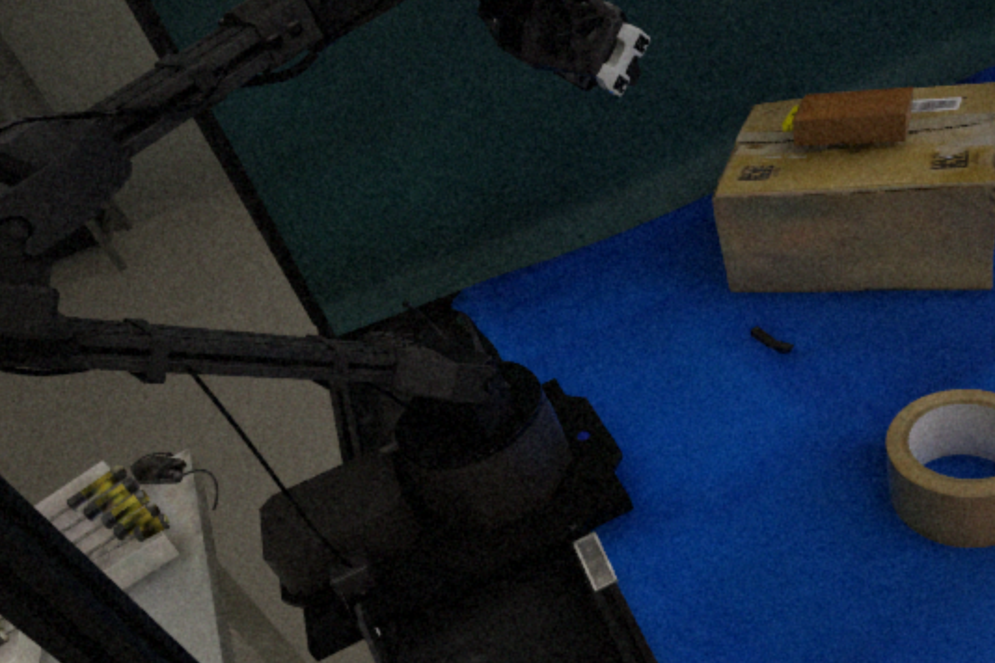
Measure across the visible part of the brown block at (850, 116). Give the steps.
True size ≈ 10.8 cm
Edge pixels: (792, 119), (910, 114)
Apparent size = √((910 - 792)² + (119 - 114)²) = 118 px
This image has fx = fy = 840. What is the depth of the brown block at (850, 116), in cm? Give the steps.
Depth = focal length × true size / apparent size = 840 × 10.8 / 118 = 76.9 cm
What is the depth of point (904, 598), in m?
0.570
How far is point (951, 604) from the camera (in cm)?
55.9
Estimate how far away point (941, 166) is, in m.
0.747
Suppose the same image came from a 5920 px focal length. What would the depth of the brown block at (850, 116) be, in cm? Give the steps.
Depth = focal length × true size / apparent size = 5920 × 10.8 / 118 = 541.8 cm
